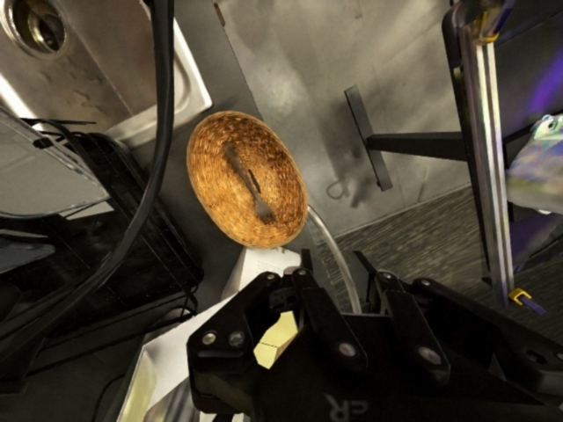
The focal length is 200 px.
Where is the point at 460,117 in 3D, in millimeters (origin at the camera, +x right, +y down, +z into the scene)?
(338, -177, 381)

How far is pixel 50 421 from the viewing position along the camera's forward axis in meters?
0.397

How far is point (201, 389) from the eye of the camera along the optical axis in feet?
0.231

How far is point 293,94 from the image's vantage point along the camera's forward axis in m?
1.083

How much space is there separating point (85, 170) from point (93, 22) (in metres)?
0.339

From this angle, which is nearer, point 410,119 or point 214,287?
point 214,287

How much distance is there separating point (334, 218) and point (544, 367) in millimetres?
1320

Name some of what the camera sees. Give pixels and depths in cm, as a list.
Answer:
- grey slab [18, 252]: 29.5 cm
- black dish rack [146, 236]: 26.4 cm
- utensil [263, 207]: 36.3 cm

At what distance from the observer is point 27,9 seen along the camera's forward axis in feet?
1.265

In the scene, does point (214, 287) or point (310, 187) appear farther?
point (310, 187)

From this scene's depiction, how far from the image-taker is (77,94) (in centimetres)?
41.4

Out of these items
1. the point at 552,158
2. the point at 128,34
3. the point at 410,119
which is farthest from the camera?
the point at 410,119

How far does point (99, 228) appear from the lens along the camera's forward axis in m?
0.371

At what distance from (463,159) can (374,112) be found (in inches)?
28.10

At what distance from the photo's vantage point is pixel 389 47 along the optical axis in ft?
3.378

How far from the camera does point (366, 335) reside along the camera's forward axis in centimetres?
7.9

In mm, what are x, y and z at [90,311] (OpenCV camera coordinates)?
(-416, 219, 438)

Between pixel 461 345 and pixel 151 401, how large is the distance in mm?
317
